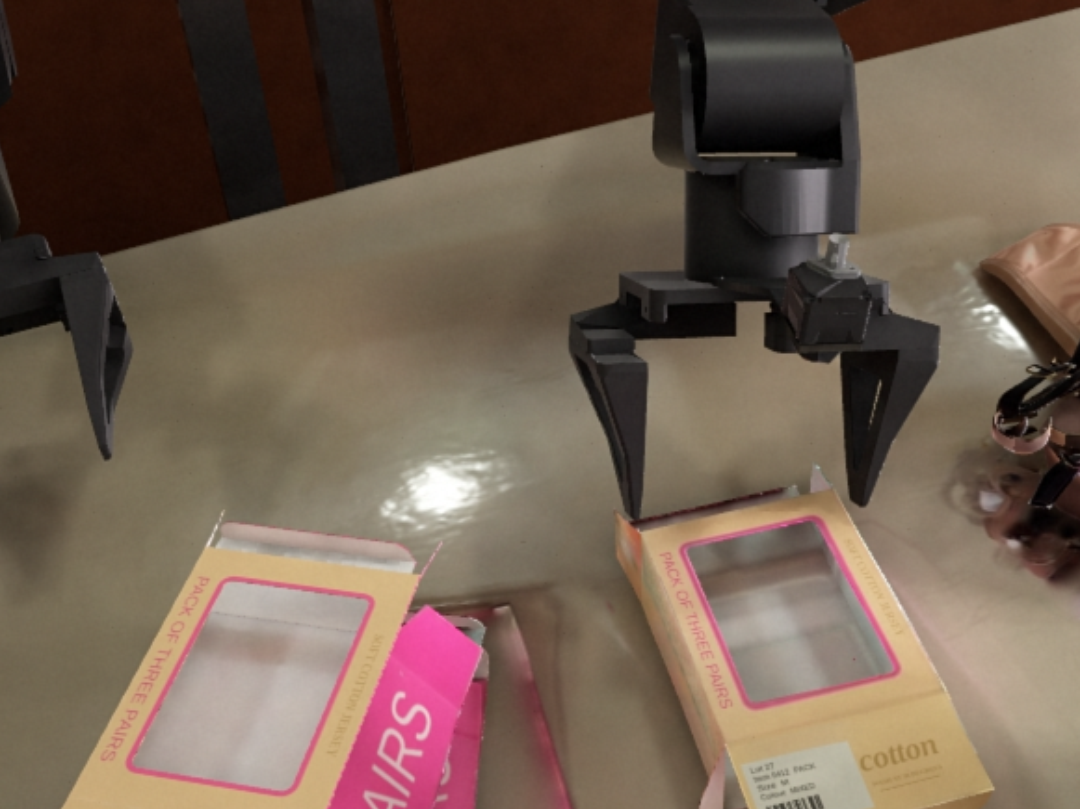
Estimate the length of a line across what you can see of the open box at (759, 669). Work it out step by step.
True size ≈ 10.4 cm
Edge pixels: (676, 692), (913, 628)
Size in pixels = √((913 - 676)² + (692 - 628)²) = 245 px
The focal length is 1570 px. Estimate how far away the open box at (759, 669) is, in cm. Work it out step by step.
Depth = focal length · true size / size in pixels = 1570 · 10.4 / 245 = 66.6 cm
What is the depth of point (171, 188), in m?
2.067
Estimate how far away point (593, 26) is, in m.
2.091
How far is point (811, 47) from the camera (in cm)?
62.5
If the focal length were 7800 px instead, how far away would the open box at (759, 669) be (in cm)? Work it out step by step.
Depth = focal length · true size / size in pixels = 7800 · 10.4 / 245 = 331.1 cm
